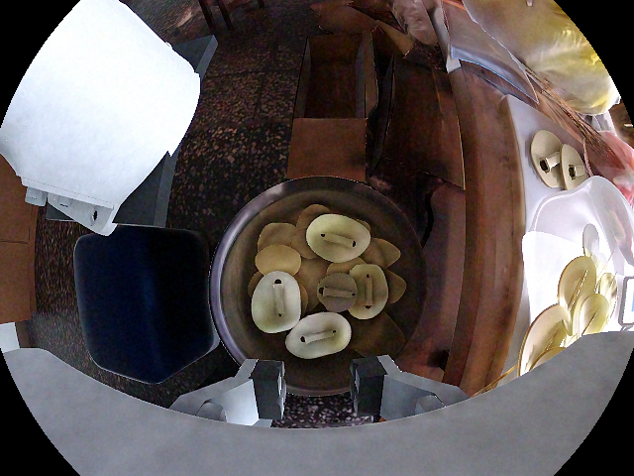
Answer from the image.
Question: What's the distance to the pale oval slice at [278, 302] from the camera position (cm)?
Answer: About 28.6 cm.

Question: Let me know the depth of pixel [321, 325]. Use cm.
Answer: About 30.0 cm.

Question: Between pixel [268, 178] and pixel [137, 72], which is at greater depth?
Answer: Pixel [268, 178].

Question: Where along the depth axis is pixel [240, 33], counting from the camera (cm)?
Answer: About 63.6 cm.

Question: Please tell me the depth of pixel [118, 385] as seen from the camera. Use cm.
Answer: About 54.4 cm.

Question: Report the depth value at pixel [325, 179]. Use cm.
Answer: About 26.2 cm.

